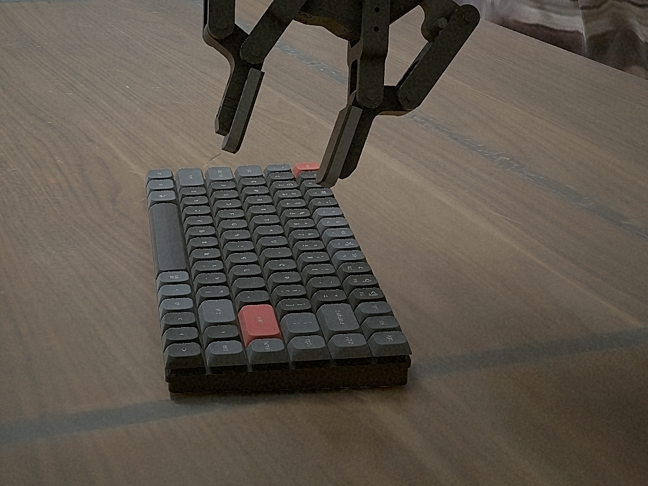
is the camera less than 360cm away from point (x=45, y=28)
Yes or no?
Answer: Yes.
Work out how far the black keyboard at (x=308, y=317) is from the camera's viewpoint. Answer in centimeters.
Answer: The black keyboard at (x=308, y=317) has a depth from the camera of 70.4cm.
From where this photo was taken, how far away is point (x=335, y=473) (centimeters)?
Answer: The range from the camera to point (x=335, y=473) is 59.9cm.
What is the distance between the camera and point (x=633, y=121) (centimeters)?
Answer: The distance from the camera to point (x=633, y=121) comes out to 117.9cm.
closer to camera: point (x=579, y=170) or point (x=50, y=413)?
Answer: Weighing point (x=579, y=170) against point (x=50, y=413) for camera distance, the nearer is point (x=50, y=413).
Find the distance between point (x=552, y=132) and the camera. Answer in centimeters.
Answer: In this image, the depth of point (x=552, y=132) is roughly 113.8cm.
Is point (x=470, y=186) less than 200cm away from where the picture was taken? Yes or no?
Answer: Yes.
